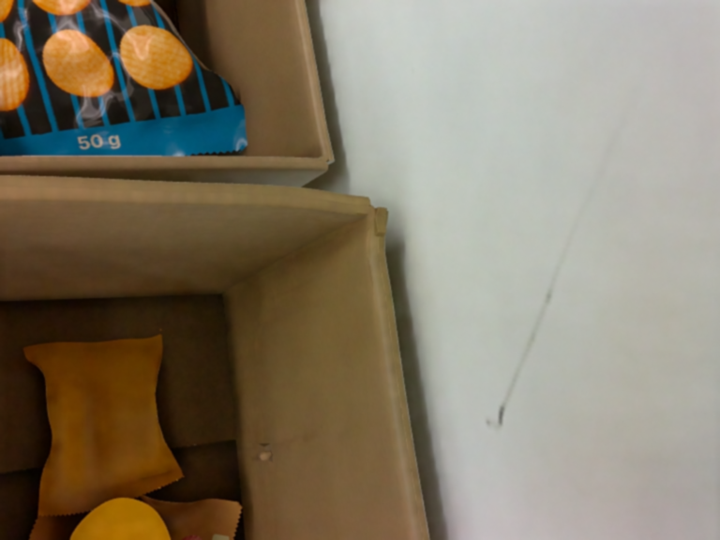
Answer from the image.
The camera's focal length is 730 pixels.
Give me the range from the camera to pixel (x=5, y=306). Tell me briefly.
36.3 cm or so.
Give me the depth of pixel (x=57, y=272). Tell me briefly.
Close to 31.7 cm.
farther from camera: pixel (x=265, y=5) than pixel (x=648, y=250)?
Yes.
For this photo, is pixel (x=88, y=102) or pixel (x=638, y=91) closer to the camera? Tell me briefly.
Pixel (x=638, y=91) is closer.
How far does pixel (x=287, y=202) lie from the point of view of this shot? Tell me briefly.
I'd estimate 25.8 cm.
